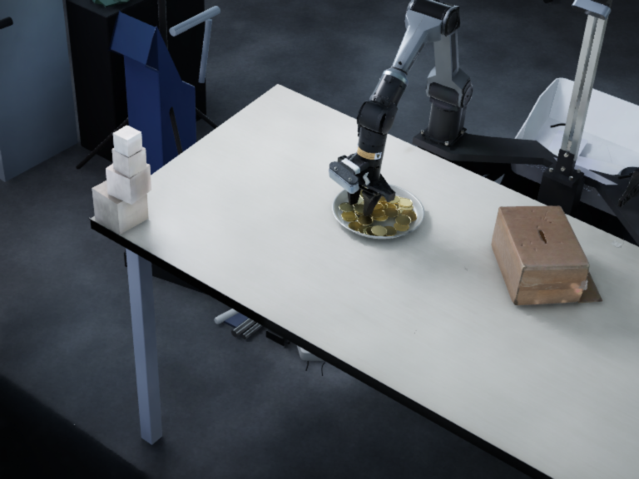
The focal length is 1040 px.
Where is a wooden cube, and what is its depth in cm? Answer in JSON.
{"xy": [124, 220], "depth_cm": 215.9}
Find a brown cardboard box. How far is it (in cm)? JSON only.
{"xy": [562, 269], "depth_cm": 200.2}
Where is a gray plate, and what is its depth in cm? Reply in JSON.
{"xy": [342, 198], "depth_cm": 229.8}
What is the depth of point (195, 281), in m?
2.077
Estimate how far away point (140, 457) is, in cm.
265.9
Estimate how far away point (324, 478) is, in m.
2.637
